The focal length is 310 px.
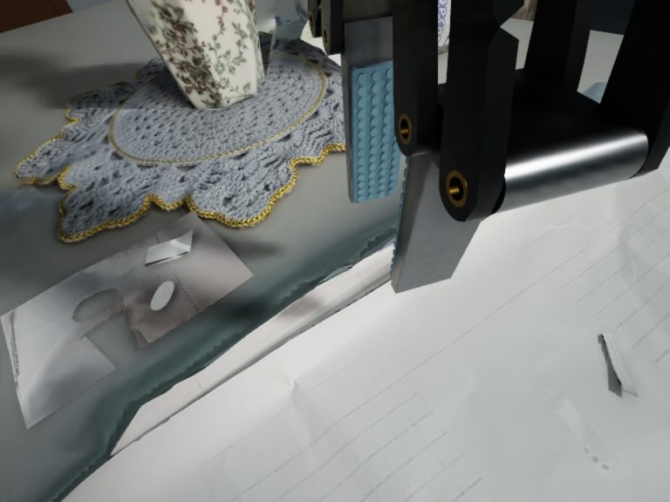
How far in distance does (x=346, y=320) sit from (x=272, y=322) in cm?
4.0

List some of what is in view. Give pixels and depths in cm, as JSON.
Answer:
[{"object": "small paper scrap", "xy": [178, 244], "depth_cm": 23.6}, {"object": "small paper strip", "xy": [617, 364], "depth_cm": 14.7}, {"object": "paper offcut", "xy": [51, 375], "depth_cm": 18.6}]

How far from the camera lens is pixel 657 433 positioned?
0.13 metres

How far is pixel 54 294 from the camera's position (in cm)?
22.3

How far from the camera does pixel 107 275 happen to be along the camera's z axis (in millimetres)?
229

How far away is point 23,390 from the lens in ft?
0.59

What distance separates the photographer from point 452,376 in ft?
0.49

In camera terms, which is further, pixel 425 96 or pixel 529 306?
pixel 529 306

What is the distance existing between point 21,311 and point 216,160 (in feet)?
0.62

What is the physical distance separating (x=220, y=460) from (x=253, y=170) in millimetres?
227

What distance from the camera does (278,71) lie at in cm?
42.4

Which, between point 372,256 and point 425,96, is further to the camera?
point 372,256

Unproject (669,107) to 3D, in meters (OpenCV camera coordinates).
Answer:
(0.050, -0.022, 0.046)

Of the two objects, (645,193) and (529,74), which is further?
(645,193)

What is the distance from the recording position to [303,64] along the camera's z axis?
0.43m

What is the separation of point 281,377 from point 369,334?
4.9cm

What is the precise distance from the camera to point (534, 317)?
0.535ft

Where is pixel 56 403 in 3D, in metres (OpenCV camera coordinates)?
(-0.156, 0.086, 0.174)
